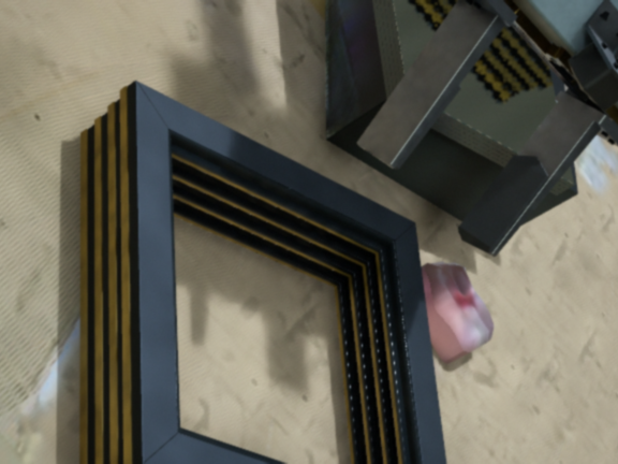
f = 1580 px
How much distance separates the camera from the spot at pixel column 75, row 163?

80.8cm

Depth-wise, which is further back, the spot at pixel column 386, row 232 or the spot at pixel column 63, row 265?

the spot at pixel column 386, row 232

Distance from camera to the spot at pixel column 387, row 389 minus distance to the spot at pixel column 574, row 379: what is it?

-21.5cm

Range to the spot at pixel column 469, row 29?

77.2cm

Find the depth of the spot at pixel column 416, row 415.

83.6cm

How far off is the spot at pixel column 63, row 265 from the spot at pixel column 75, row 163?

6.4cm

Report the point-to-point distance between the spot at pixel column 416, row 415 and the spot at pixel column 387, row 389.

2.9cm

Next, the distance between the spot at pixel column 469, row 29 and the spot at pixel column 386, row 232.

15.9cm

